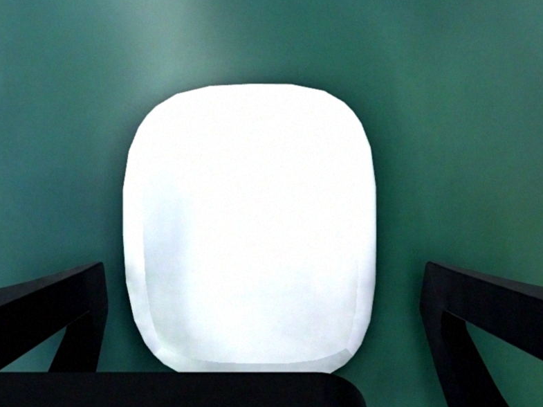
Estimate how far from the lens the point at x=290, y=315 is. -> 140 mm.
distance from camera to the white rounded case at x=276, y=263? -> 138 mm.
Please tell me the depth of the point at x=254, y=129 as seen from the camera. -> 137 mm.
